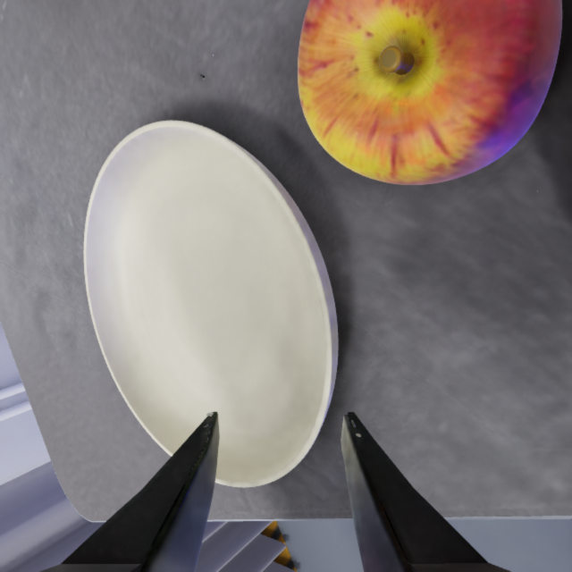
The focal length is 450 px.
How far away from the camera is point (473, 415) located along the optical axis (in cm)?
17.9

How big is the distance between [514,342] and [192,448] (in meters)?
0.12

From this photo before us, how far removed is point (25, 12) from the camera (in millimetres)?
336

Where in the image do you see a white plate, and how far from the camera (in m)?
[189,324], 0.279 m

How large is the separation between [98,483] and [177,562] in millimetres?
383

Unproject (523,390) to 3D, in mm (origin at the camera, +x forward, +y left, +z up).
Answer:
(165, -87, -38)

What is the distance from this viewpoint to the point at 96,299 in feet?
1.00

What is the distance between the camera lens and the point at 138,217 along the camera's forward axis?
0.29 meters

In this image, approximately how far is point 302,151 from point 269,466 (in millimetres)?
159

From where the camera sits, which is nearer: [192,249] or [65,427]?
[192,249]

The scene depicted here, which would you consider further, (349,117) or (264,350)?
(264,350)

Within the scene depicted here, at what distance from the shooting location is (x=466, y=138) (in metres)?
0.11

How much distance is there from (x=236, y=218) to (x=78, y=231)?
0.596ft

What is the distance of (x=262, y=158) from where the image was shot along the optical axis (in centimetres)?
22.1

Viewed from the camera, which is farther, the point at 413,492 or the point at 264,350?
the point at 264,350

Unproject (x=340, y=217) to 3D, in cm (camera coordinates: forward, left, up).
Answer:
(19.9, -2.4, 3.0)

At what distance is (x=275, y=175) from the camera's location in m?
0.22

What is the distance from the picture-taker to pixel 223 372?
0.27 metres
